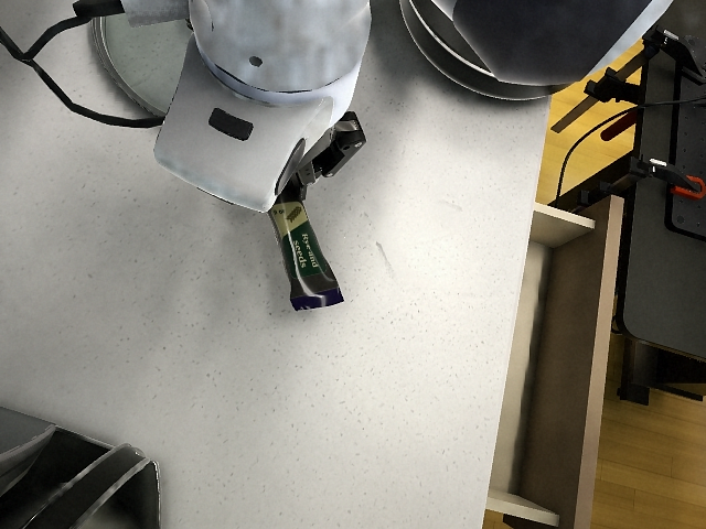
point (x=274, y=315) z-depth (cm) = 47
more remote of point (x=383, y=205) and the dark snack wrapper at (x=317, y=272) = point (x=383, y=205)
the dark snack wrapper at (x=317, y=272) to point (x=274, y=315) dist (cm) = 7
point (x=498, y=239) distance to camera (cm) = 52
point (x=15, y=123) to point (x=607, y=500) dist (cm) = 158
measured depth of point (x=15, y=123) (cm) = 47
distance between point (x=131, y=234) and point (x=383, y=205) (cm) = 25
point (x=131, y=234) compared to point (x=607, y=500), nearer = point (x=131, y=234)
